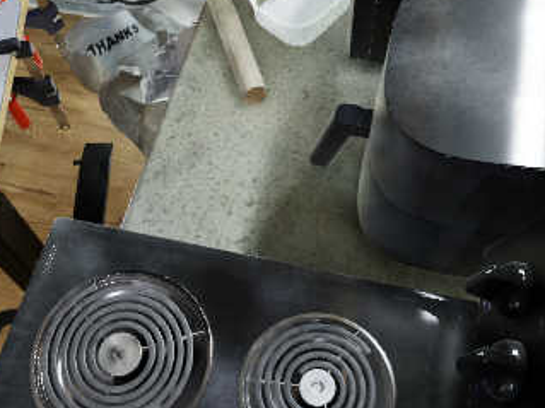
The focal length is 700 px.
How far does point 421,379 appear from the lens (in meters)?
0.809

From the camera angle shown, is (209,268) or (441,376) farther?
(209,268)

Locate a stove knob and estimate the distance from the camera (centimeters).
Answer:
(503, 284), 59.9 centimeters

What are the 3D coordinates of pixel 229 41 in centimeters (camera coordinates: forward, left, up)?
(105.5, 6.5, 24.6)

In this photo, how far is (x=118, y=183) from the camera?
1.991 m

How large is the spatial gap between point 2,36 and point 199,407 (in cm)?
71.7

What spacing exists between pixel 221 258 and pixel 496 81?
390 mm

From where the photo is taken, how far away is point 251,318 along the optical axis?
33.40 inches

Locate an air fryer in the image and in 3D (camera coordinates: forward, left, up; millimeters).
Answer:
(455,128), at (677, -177, 73)

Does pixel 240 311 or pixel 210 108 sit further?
pixel 210 108

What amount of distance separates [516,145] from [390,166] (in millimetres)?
136

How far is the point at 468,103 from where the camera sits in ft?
2.260

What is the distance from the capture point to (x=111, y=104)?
1.737 m

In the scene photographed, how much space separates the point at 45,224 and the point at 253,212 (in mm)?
1147

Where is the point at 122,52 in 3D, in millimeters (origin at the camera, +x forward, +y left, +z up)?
(1876, 407, 411)

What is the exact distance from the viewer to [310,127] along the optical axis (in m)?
1.028

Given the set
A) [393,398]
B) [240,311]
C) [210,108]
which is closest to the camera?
[393,398]

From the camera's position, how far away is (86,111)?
2.107 m

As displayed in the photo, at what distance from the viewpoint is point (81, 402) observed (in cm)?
79.7
